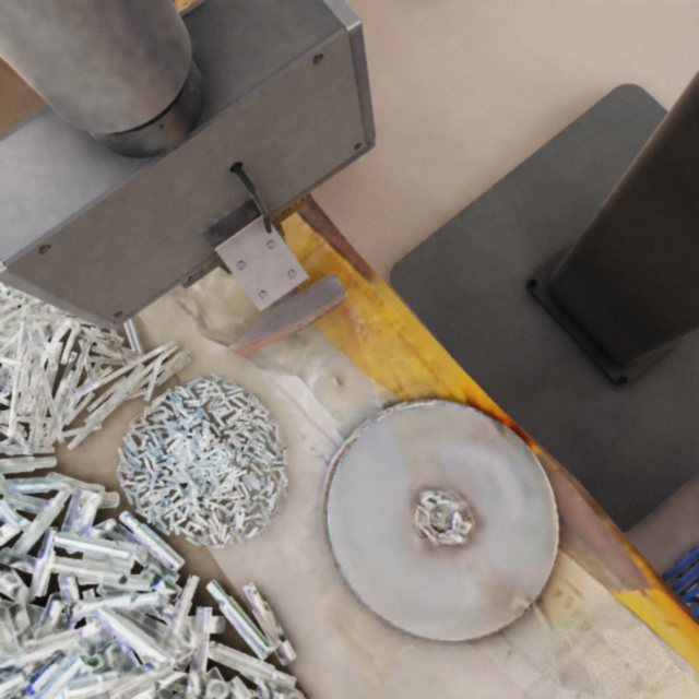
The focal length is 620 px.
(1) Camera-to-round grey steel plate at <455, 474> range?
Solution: 13.6 inches.
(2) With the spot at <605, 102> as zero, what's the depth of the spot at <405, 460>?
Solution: -23.0 inches.
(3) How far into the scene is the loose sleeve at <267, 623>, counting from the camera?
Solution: 13.5 inches.
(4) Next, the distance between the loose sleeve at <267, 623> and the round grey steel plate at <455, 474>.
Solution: 5.2 inches.
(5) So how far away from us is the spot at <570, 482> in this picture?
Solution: 13.7 inches.
